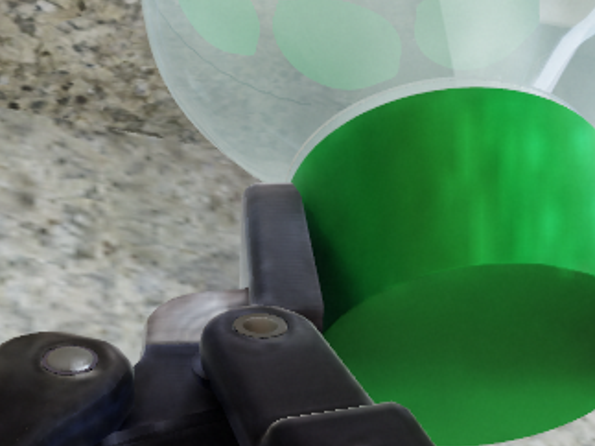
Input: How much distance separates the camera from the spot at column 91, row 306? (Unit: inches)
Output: 25.5 inches
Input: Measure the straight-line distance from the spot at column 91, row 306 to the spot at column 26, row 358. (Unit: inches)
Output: 21.2 inches
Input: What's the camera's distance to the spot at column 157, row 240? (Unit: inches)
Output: 27.1 inches
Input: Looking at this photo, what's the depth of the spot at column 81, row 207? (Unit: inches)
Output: 26.8 inches
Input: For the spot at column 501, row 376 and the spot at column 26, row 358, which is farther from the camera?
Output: the spot at column 501, row 376
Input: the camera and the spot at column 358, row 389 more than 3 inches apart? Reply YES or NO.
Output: YES
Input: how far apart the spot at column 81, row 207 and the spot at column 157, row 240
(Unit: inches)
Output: 1.8 inches
